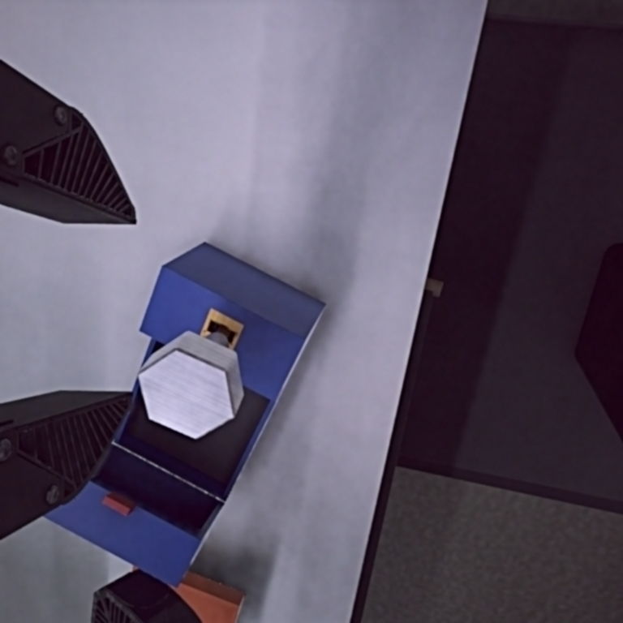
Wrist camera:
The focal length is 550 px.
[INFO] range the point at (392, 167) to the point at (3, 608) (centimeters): 46.6
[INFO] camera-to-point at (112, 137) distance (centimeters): 29.8
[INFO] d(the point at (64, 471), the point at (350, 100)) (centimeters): 20.6
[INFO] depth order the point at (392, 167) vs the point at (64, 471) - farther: point at (392, 167)
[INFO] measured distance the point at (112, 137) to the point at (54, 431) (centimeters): 20.5
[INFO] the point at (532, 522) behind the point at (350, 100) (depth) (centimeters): 76.1
